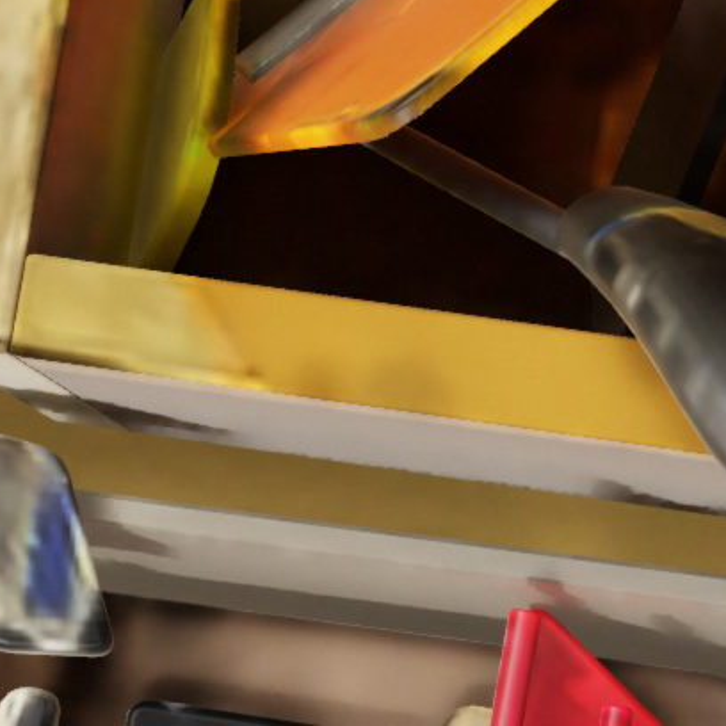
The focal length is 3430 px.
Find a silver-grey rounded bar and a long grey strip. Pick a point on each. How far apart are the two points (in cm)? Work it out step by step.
Silver-grey rounded bar: at (24, 536), depth ≈ 51.8 cm
Long grey strip: at (299, 25), depth ≈ 55.4 cm
Offset across the image ≈ 8.8 cm
Depth offset = 55.4 - 51.8 = 3.6 cm
Total distance = √(offset across the image² + depth offset²) = √(8.8² + 3.6²) = 9.5 cm
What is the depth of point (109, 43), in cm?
52.1
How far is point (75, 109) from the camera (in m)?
0.503
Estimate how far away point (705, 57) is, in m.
0.521
